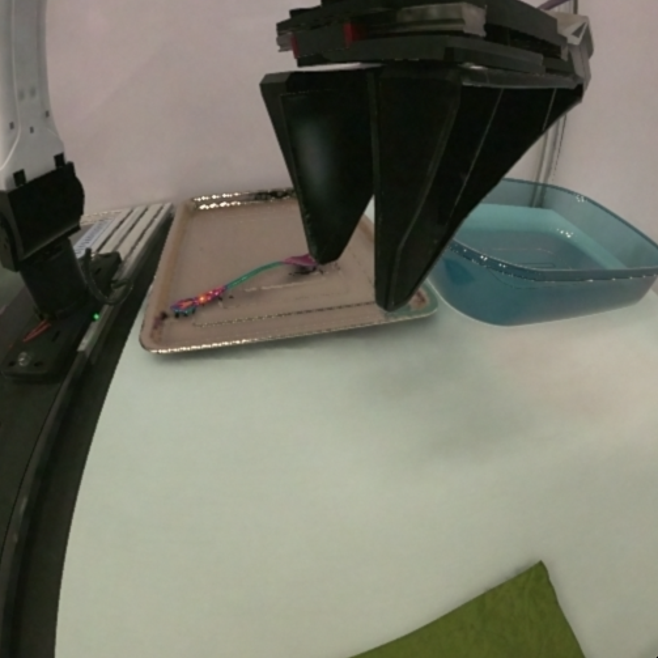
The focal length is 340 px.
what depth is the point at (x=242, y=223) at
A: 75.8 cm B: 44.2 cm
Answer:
B
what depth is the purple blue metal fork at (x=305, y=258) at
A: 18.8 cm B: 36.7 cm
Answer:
B
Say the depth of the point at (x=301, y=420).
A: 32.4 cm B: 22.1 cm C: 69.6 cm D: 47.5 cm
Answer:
B
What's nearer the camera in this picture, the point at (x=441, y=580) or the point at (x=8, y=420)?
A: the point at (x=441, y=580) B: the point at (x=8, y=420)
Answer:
A
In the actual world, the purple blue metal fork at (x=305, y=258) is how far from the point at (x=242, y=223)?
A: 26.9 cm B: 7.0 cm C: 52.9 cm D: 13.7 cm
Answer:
D
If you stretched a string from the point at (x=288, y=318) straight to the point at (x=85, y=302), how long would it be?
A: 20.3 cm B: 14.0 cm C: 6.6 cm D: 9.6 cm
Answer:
A
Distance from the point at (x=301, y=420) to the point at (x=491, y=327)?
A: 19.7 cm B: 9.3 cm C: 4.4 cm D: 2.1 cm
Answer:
A
